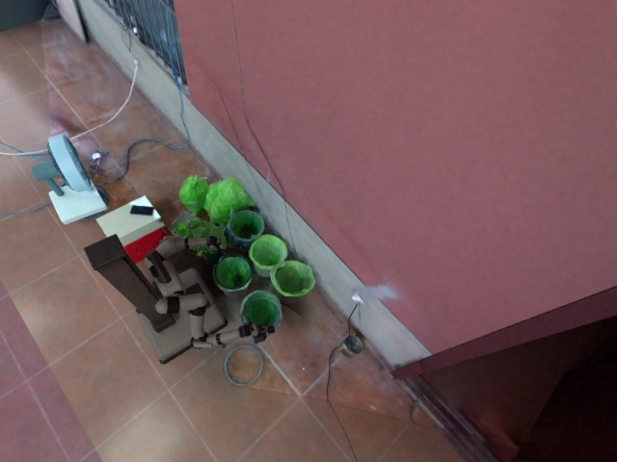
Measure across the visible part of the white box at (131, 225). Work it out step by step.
Physical size ≈ 25.8 cm
Edges: (122, 206), (138, 238)
Size in pixels = √((138 − 122)² + (238 − 206)²) = 36 px
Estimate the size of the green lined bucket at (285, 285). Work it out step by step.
Physical size ≈ 28.3 cm
Edges: (274, 287), (312, 273)
Size in pixels = √((312 − 274)² + (287 − 273)²) = 40 px
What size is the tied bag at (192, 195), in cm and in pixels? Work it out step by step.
Physical size ≈ 30.5 cm
Edges: (190, 211), (196, 175)
Size in pixels = √((196 − 190)² + (211 − 175)²) = 36 px
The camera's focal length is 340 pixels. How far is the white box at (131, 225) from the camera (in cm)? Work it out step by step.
Depth = focal length × physical size / size in pixels = 340 × 25.8 / 36 = 243.7 cm
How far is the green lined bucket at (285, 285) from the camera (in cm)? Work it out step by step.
Depth = focal length × physical size / size in pixels = 340 × 28.3 / 40 = 240.6 cm
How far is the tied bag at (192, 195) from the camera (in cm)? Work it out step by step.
Depth = focal length × physical size / size in pixels = 340 × 30.5 / 36 = 288.1 cm
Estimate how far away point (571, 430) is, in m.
2.102
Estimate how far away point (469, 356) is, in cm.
163.5
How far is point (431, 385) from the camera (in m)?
2.452
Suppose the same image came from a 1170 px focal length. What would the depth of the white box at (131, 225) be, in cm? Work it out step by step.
Depth = focal length × physical size / size in pixels = 1170 × 25.8 / 36 = 838.5 cm
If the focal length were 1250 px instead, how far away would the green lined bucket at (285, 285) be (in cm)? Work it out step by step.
Depth = focal length × physical size / size in pixels = 1250 × 28.3 / 40 = 884.4 cm
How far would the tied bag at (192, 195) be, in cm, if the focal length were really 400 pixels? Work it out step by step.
Depth = focal length × physical size / size in pixels = 400 × 30.5 / 36 = 338.9 cm
